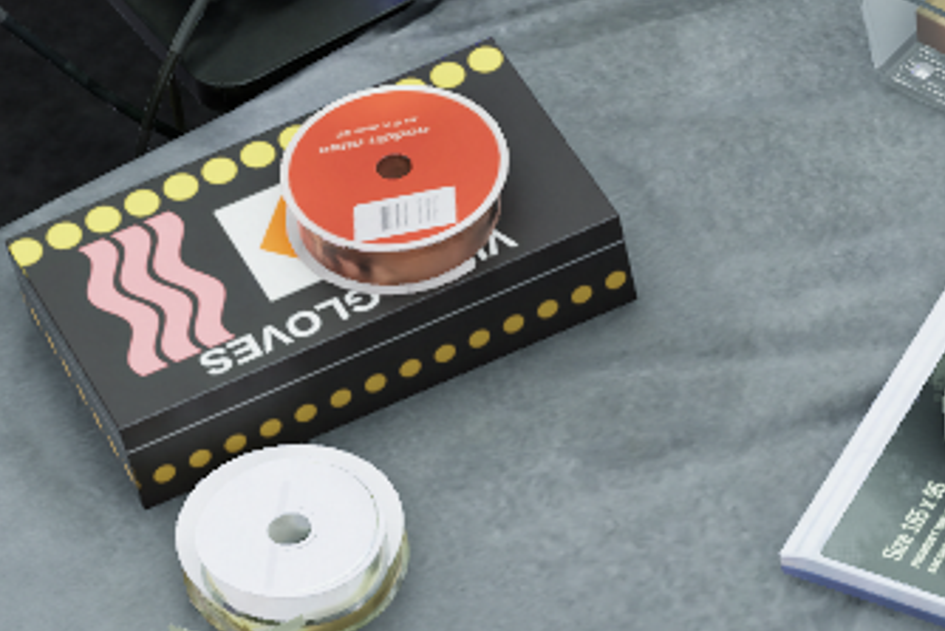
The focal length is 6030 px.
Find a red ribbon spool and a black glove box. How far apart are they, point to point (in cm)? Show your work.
Red ribbon spool: at (369, 227), depth ≈ 259.7 cm
Black glove box: at (165, 363), depth ≈ 258.7 cm
Gap in the image plane ≈ 10.4 cm
Depth gap = 259.7 - 258.7 = 1.0 cm
Total distance = sqrt(gap in the image plane^2 + depth gap^2) = sqrt(10.4^2 + 1.0^2) = 10.4 cm
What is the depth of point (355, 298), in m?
2.61
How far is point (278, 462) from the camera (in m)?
2.56
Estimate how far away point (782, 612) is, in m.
2.54
